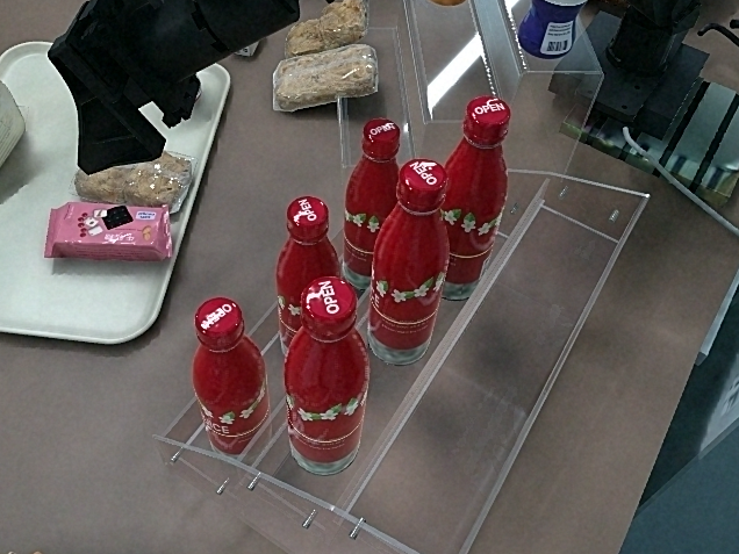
Depth-wise, the wrapped snack seen at <310, 40> exceeds pixel <116, 306> by 172 millimeters.
Between pixel <236, 139> and the pink pack seen at <114, 234>, the lens is nearest to the pink pack seen at <114, 234>.
Pixel <158, 138> lies at roughly 519 millimeters from the camera.
The blue gum bottle seen at <553, 42> appears at a camera distance of 637 millimeters.
